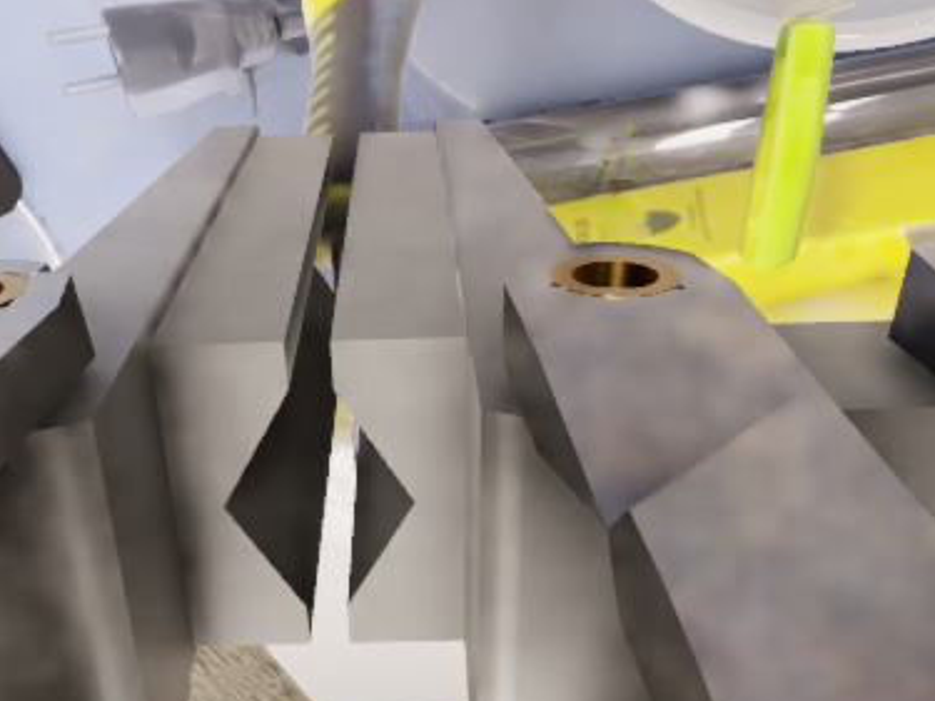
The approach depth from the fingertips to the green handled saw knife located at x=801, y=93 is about 147 mm.
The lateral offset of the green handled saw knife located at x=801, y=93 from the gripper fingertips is 97 mm to the right.
